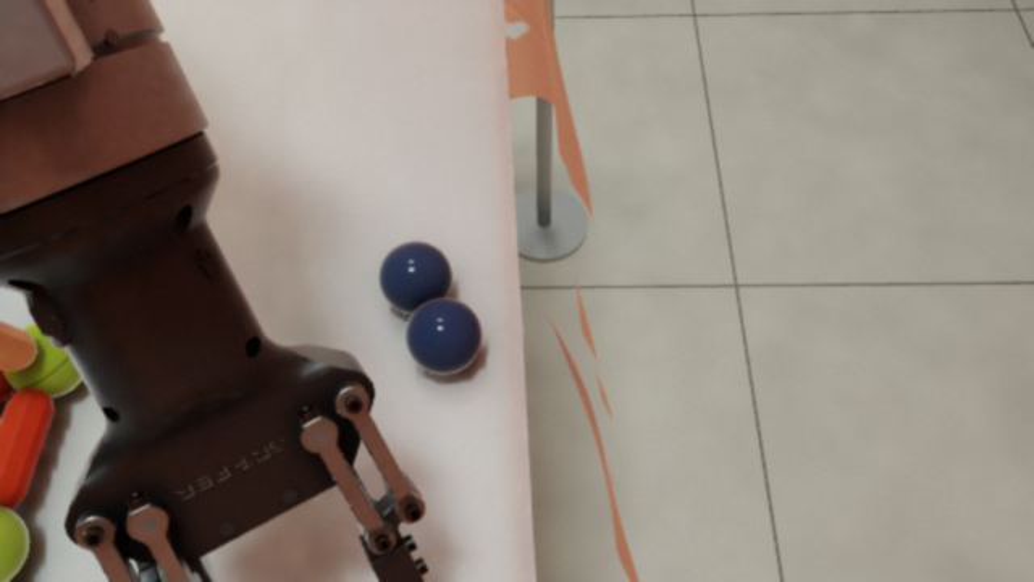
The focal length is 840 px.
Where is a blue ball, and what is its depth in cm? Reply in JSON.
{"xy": [428, 335], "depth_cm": 36.4}
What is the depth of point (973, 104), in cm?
145.4
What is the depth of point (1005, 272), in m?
1.276
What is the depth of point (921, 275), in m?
1.276
